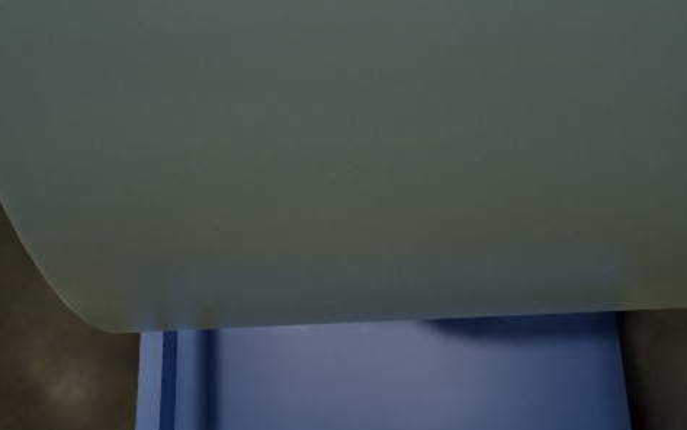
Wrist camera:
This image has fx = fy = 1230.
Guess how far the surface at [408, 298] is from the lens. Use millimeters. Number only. 79
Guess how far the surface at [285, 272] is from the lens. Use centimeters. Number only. 7.4
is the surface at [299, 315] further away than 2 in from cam yes
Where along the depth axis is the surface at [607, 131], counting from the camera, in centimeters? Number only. 6.3
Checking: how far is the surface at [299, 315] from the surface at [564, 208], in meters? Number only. 0.023
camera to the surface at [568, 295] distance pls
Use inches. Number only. 3.1
